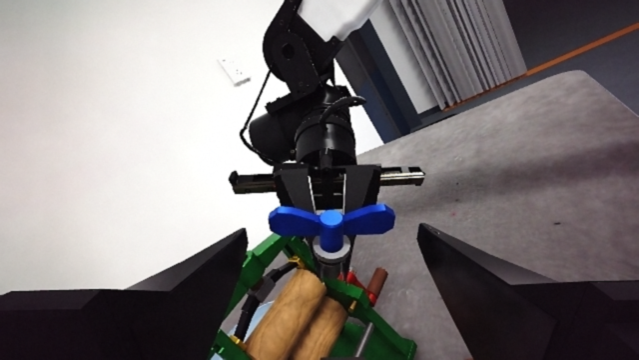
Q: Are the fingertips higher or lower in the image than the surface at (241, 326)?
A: In the image, the fingertips appear higher than the surface at (241, 326).
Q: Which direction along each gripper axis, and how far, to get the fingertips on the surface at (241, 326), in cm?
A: Move 7.4 centimeters left, 12.3 centimeters down and 5.0 centimeters forward.
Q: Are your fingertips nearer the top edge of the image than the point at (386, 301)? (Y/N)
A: Y.
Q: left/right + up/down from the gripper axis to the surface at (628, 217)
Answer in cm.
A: Aligning the claw with the surface at (628, 217) in the gripper's own frame takes 31.6 centimeters right and 5.8 centimeters down.
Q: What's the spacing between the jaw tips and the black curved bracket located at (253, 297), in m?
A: That's about 0.142 meters.
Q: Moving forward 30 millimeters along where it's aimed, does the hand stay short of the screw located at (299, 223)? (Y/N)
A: N
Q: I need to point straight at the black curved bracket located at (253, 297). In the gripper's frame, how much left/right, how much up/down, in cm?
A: You'd move 6.7 centimeters left and 10.7 centimeters down.
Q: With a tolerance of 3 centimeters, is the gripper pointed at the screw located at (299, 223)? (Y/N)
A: Y
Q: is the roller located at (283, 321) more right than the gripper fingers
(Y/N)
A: N
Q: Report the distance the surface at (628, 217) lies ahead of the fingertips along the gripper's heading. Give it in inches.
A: Close to 5.1 inches.
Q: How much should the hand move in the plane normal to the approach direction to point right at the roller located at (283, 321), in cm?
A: Shift 4.0 centimeters left and 12.8 centimeters down.
